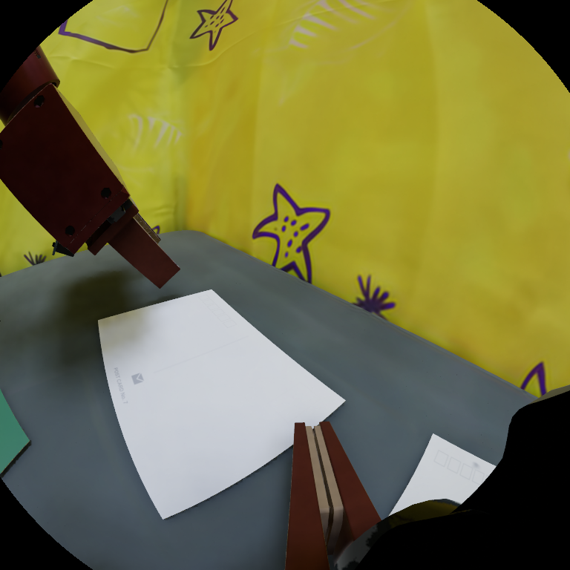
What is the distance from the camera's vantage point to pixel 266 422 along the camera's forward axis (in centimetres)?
9.3

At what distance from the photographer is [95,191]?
0.255 ft

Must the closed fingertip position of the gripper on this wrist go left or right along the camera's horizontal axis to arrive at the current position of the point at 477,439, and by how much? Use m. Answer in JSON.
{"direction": "right", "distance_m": 0.095}

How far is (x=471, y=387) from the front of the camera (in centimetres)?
11.3

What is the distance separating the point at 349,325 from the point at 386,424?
0.281ft

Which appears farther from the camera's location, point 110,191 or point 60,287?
point 60,287

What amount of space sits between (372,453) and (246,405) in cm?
6.2

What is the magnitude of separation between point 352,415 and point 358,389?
19mm

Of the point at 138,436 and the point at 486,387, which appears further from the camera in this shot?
the point at 486,387

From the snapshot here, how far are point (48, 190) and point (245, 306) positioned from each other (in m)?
0.154

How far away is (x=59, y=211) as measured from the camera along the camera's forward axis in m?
0.069

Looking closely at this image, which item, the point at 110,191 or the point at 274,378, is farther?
the point at 274,378

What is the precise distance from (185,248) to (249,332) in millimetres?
195

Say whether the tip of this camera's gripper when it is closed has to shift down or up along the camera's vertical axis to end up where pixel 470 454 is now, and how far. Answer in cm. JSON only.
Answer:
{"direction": "down", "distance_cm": 2.6}

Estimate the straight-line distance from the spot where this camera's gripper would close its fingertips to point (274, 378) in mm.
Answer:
51

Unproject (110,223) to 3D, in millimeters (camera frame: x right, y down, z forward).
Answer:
(-97, -34, 104)

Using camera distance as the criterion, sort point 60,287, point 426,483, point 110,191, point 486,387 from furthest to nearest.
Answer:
point 60,287 → point 486,387 → point 110,191 → point 426,483

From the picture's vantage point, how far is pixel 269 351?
136 millimetres

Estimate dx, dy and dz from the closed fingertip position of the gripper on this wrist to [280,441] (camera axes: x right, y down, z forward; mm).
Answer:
(-11, 8, 16)

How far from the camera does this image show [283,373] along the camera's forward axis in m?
0.121

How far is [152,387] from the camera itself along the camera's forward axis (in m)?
0.099

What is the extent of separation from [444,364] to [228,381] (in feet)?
0.473

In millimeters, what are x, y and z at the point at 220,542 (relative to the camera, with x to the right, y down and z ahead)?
(-22, 87, 43)

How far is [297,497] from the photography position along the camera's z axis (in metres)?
0.035

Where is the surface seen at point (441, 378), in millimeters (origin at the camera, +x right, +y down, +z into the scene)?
(102, 61, 122)

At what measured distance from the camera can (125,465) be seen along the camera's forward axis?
0.060 meters

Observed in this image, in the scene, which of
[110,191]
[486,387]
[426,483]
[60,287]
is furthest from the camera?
[60,287]
